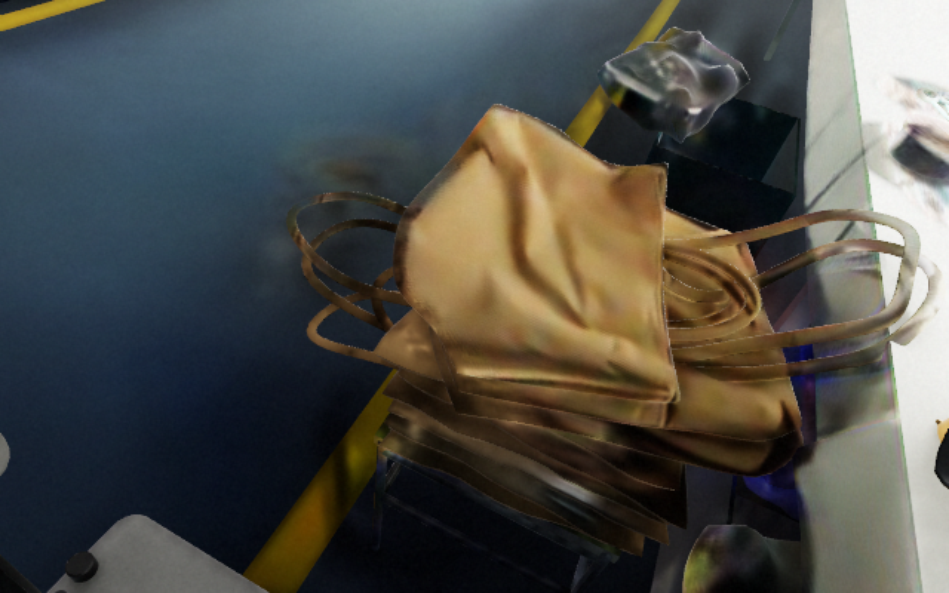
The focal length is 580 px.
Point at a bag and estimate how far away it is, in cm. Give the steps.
Location: (571, 277)
Opposite edges: (401, 216), (883, 353)
Size in pixels = sqrt((883 - 401)^2 + (353 - 216)^2) = 501 px
Physical size: about 55.3 cm
Depth = focal length * physical size / size in pixels = 580 * 55.3 / 501 = 64.0 cm
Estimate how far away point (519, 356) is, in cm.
60.8
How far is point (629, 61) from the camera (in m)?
1.58
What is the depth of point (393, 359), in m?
0.74
